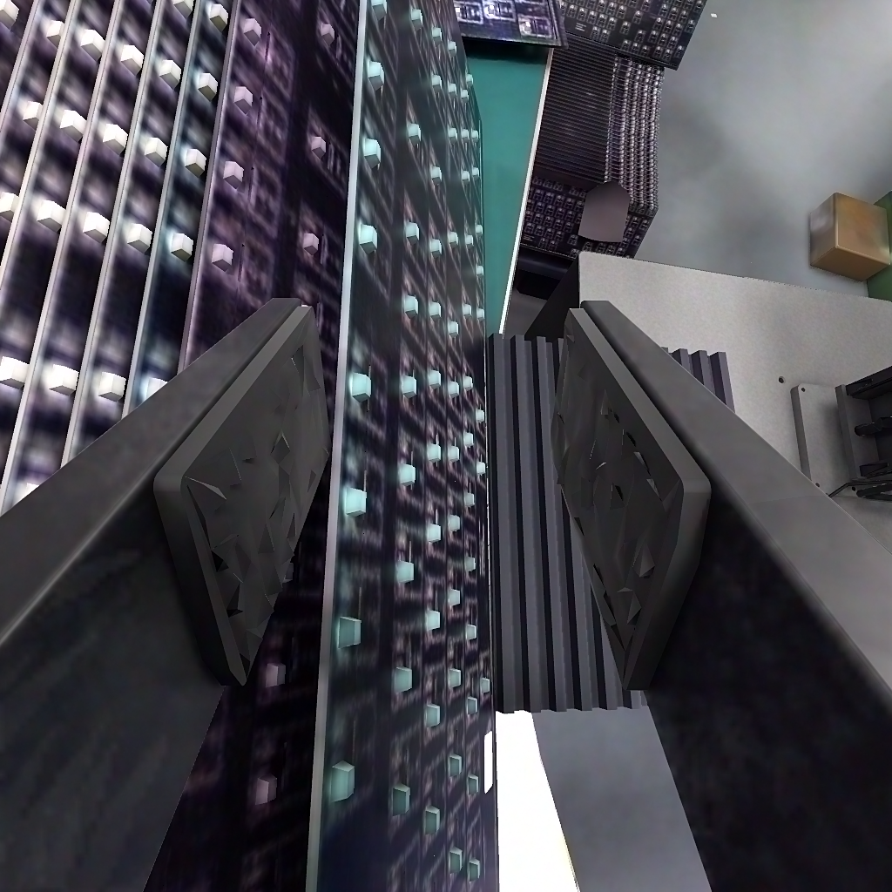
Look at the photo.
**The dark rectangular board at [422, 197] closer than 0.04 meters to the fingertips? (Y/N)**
N

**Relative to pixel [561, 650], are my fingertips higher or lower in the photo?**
higher

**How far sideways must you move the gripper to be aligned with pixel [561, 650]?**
0.041 meters to the right

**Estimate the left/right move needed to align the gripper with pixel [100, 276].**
0.057 meters to the left

